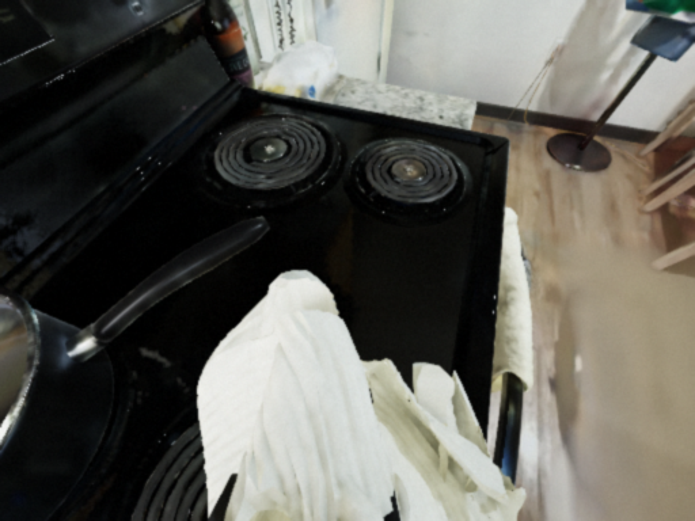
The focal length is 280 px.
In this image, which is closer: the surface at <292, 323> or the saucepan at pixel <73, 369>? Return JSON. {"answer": "surface at <292, 323>"}
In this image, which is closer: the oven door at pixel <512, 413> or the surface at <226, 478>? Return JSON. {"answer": "surface at <226, 478>"}
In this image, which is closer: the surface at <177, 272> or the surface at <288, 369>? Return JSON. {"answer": "surface at <288, 369>"}
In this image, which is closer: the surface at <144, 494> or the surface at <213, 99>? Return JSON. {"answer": "surface at <144, 494>"}
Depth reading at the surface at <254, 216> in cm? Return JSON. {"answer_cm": 40.4}
